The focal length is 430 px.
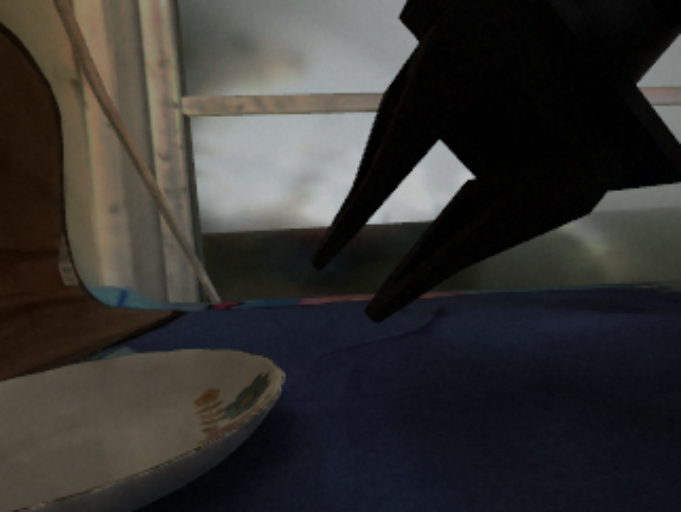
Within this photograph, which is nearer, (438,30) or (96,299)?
(438,30)

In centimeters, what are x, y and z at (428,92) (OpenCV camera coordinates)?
(2.5, -4.3, 11.3)

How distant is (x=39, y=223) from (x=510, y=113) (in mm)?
422

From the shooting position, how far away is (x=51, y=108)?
0.445 m

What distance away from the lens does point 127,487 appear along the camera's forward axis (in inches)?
3.50

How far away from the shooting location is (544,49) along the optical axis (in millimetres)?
116

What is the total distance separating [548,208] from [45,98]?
476 mm

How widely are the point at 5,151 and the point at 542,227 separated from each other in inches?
16.68

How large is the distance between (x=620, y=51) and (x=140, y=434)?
194 mm

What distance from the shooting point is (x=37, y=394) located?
169 mm

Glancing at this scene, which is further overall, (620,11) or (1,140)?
(1,140)

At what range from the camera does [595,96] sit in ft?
0.407

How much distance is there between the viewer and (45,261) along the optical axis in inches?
16.10

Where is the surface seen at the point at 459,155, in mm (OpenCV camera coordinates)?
(52, -41, 175)

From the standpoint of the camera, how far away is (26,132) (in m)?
0.409

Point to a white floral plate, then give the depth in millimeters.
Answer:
[117, 445], 141 millimeters

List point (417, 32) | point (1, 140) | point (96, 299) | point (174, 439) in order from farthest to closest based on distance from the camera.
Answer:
point (96, 299)
point (1, 140)
point (417, 32)
point (174, 439)

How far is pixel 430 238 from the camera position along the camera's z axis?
159mm
